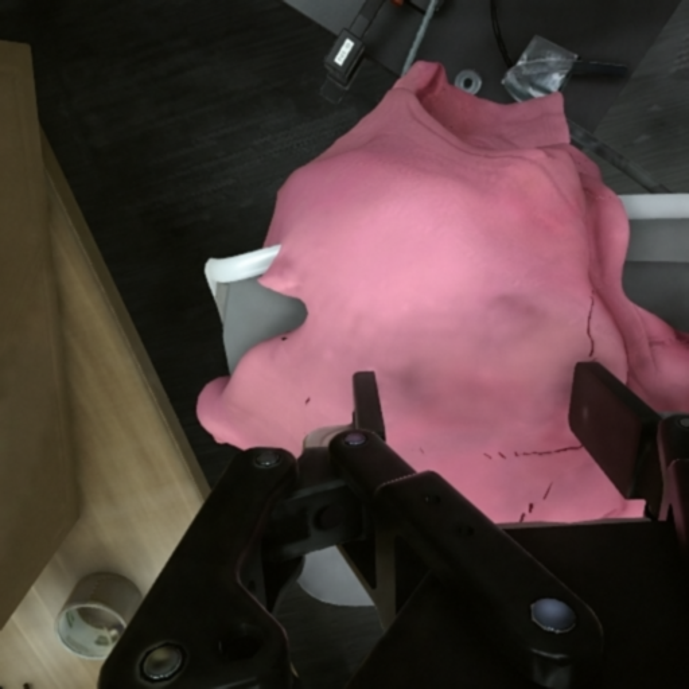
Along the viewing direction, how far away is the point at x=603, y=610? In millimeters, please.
81 mm
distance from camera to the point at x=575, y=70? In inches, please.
17.0 in
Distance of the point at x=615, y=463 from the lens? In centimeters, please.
14.3 cm
